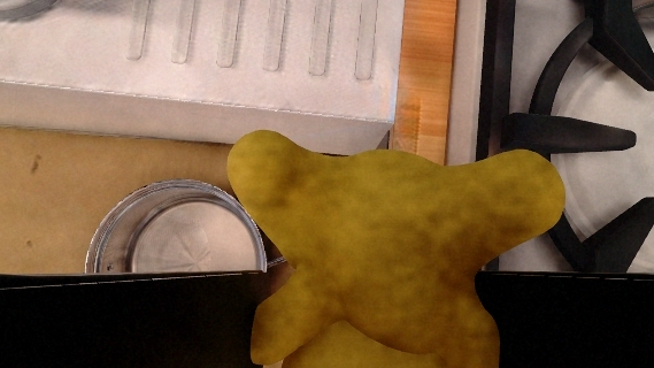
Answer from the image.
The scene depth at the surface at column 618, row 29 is 11.8 cm.
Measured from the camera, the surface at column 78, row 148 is 24.8 cm away.
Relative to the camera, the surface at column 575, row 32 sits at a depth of 12.3 cm.
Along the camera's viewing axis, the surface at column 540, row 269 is 13.1 cm out.
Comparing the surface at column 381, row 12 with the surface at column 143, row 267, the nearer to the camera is the surface at column 381, row 12.
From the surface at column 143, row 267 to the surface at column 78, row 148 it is 8.9 cm.
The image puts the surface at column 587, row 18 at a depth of 12.4 cm.
